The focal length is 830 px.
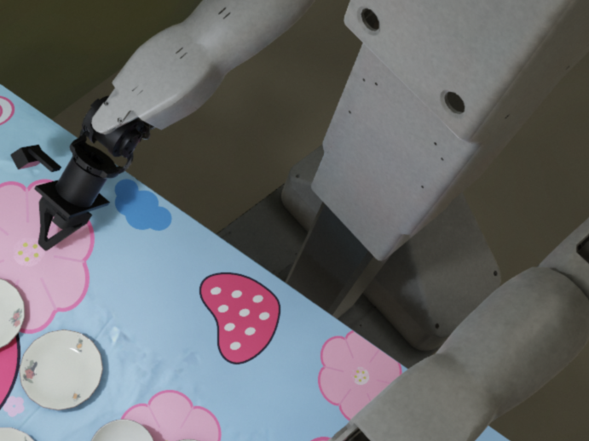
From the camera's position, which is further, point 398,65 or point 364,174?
point 364,174

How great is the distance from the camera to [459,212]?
169.2cm

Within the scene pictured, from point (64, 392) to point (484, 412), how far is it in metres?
0.630

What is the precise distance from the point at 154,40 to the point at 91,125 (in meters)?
0.142

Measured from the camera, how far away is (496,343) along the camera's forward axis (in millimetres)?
833

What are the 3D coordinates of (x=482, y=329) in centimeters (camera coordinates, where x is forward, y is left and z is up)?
(84.7, -19.0, -11.0)

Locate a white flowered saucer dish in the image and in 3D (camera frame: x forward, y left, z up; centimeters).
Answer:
(46, 363), at (118.1, 35.6, -20.5)

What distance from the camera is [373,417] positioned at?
31.26 inches

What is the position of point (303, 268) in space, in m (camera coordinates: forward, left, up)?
(1.580, -0.016, -0.091)

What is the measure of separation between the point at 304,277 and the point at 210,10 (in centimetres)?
66.8

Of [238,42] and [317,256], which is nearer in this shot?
[238,42]

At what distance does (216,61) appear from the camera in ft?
3.530

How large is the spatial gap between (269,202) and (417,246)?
382 millimetres

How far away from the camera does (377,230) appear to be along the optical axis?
3.999ft

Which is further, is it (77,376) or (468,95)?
(77,376)

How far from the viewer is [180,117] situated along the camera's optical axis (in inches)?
44.85

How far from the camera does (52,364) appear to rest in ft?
3.877

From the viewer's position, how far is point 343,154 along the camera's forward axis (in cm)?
116.3
